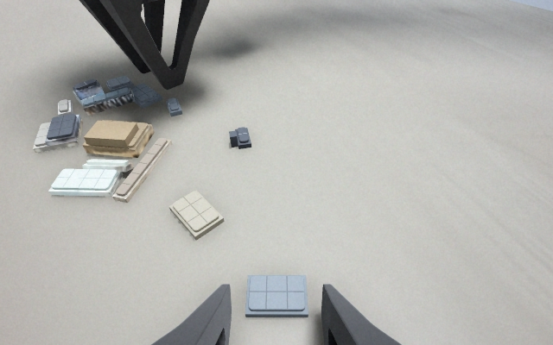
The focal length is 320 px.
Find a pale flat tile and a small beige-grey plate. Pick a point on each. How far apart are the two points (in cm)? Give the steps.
Pale flat tile: pixel (65, 183), depth ≈ 16.5 cm
Small beige-grey plate: pixel (200, 225), depth ≈ 14.7 cm
Difference across the image ≈ 7.6 cm
Depth difference = 16.5 - 14.7 = 1.8 cm
Straight-line distance = √(difference across the image² + depth difference²) = √(7.6² + 1.8²) = 7.8 cm
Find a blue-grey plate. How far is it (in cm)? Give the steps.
Pixel: (259, 296)
Edges: (246, 296), (307, 296)
Size in the image = 307 - 246 = 61 px
Actual size ≈ 2.4 cm
Depth = focal length · actual size / size in the image = 320 · 2.4 / 61 = 12.6 cm
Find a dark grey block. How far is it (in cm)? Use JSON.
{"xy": [61, 125], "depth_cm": 19.5}
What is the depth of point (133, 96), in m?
0.221
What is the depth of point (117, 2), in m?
0.157
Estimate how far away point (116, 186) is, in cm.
16.9
